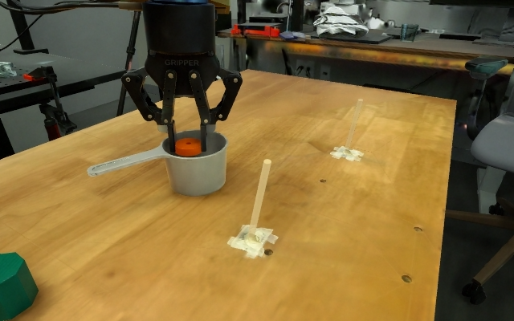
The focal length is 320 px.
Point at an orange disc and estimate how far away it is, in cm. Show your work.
Location: (186, 147)
Opposite edges: (175, 147), (200, 147)
Apparent span = 200 - 175 = 25 px
Real span ≈ 3.2 cm
Depth = focal length * real span / apparent span = 320 * 3.2 / 25 = 41.0 cm
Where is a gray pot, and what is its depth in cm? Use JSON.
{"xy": [189, 179], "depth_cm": 39.2}
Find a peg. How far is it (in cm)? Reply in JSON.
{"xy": [266, 169], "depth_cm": 29.3}
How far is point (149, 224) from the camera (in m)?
0.361
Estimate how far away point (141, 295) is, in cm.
27.8
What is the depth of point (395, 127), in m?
0.624
